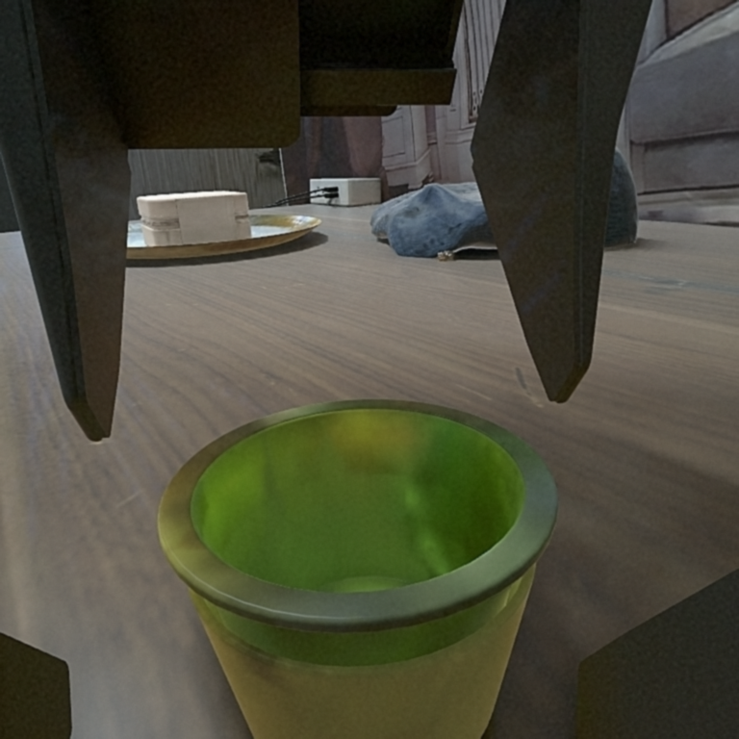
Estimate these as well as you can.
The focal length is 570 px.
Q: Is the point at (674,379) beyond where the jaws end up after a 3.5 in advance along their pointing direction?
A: Yep.
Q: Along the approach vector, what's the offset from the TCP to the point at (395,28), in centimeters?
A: Approximately 6.9 cm.
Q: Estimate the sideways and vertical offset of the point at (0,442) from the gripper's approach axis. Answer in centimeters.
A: Left: 11.4 cm, up: 1.4 cm.
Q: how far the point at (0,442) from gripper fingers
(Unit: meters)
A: Approximately 0.156 m.
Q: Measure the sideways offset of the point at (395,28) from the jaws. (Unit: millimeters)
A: Right: 13 mm.
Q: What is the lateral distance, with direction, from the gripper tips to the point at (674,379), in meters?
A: Right: 0.119 m.
